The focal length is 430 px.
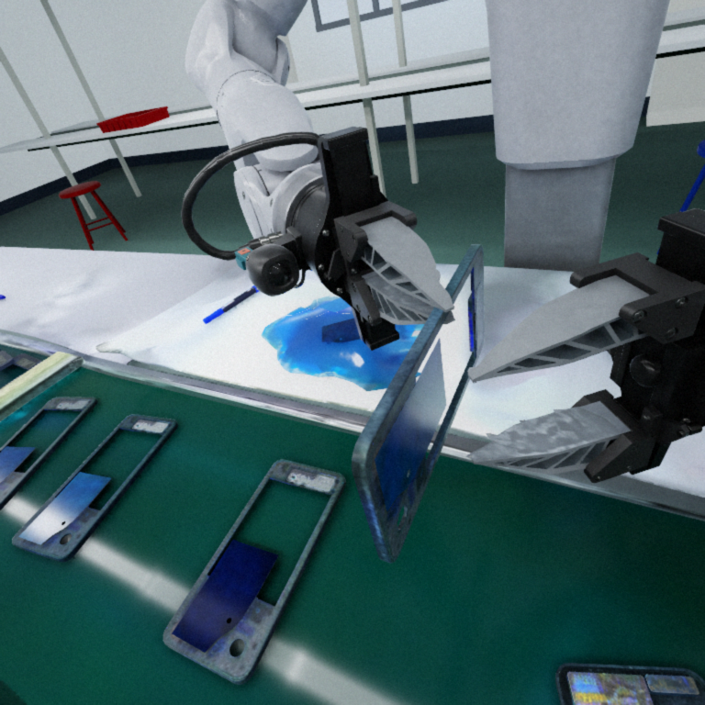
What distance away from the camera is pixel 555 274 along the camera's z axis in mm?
551

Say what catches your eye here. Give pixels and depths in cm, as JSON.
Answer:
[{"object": "dark blue rectangular sheet", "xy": [225, 590], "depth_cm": 32.6}]

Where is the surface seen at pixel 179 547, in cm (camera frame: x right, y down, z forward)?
(-14.8, 16.6, 37.1)

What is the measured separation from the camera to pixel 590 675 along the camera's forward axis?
247 mm

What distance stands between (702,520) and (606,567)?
0.262 feet

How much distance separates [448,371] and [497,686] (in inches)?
10.30

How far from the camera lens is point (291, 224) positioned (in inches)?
12.41

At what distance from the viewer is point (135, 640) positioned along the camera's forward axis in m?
0.317

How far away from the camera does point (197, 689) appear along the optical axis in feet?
0.933

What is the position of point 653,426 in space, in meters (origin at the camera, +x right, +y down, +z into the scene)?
(0.145, 0.036, 0.209)

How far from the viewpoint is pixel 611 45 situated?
415 mm

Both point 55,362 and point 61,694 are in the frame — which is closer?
point 61,694

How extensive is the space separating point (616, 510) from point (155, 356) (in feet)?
1.747

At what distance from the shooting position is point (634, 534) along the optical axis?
0.307 meters

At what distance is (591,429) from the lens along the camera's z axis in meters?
0.222

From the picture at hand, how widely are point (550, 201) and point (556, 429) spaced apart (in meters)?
0.412

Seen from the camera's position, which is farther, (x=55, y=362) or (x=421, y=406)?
(x=55, y=362)

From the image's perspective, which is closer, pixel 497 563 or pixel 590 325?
pixel 590 325
